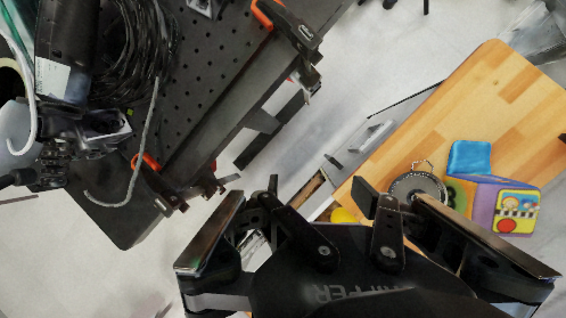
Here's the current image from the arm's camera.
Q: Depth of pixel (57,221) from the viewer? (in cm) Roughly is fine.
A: 120cm
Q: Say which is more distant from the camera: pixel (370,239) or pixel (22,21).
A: pixel (22,21)
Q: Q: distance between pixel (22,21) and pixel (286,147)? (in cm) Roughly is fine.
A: 82cm
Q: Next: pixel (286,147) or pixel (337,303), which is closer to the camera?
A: pixel (337,303)
